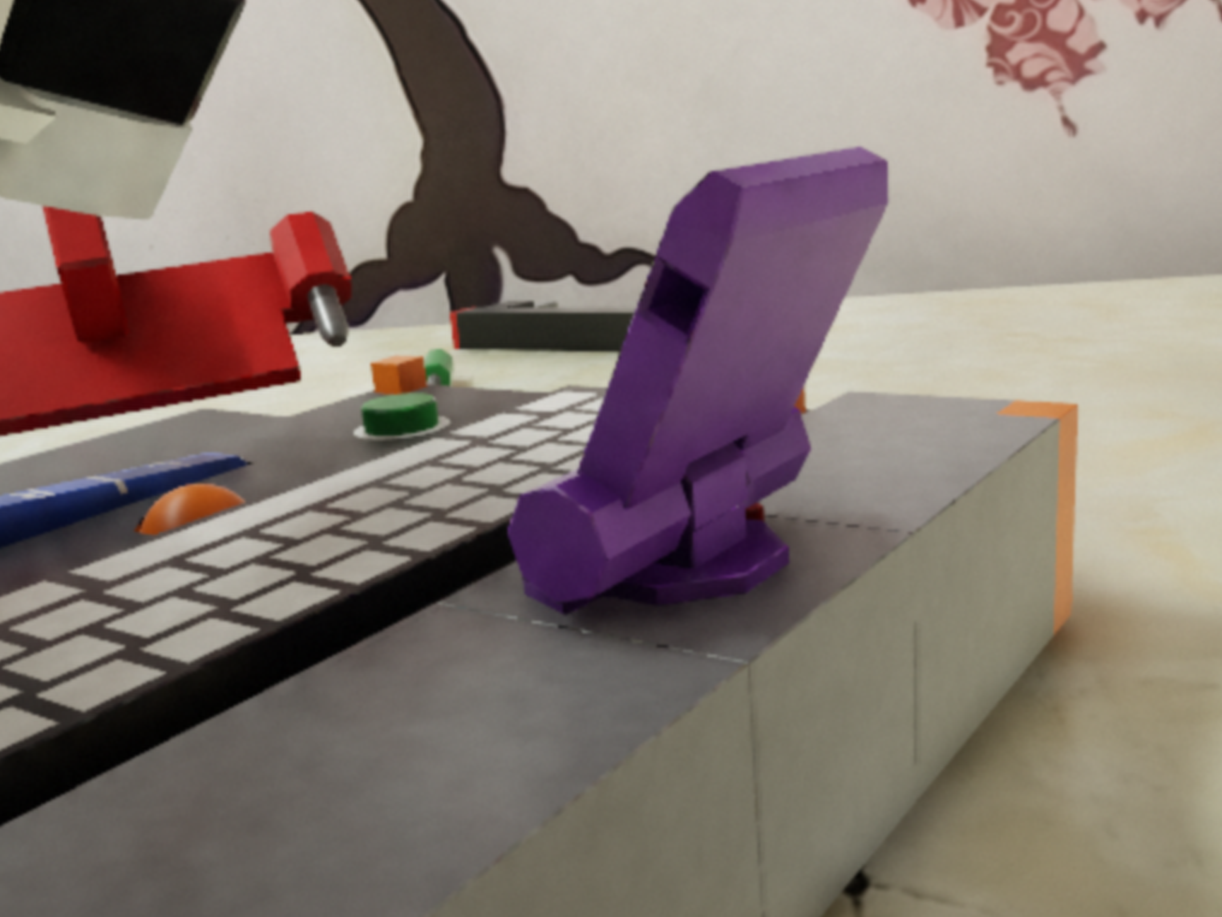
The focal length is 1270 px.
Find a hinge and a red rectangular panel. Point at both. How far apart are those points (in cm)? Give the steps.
Hinge: at (693, 400), depth ≈ 14.8 cm
Red rectangular panel: at (133, 340), depth ≈ 25.7 cm
Offset in the image plane ≈ 11.1 cm
Depth offset = 25.7 − 14.8 = 10.9 cm
Straight-line distance = √(offset in the image plane² + depth offset²) = √(11.1² + 10.9²) = 15.6 cm
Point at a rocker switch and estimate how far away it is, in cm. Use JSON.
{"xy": [3, 525], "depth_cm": 22.7}
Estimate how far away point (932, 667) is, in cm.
19.3
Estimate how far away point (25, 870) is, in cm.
11.4
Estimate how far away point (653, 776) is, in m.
0.129
